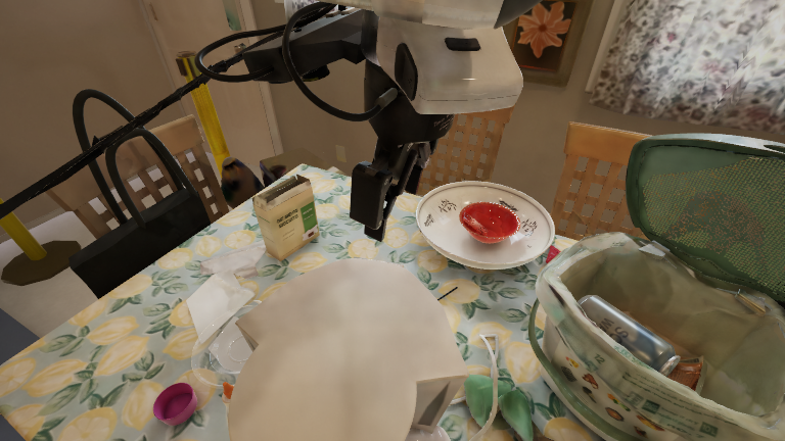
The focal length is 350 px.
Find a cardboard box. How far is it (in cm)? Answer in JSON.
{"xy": [284, 221], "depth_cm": 79.4}
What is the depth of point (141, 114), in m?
0.200
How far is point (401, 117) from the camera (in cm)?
25.6
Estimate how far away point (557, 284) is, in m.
0.499
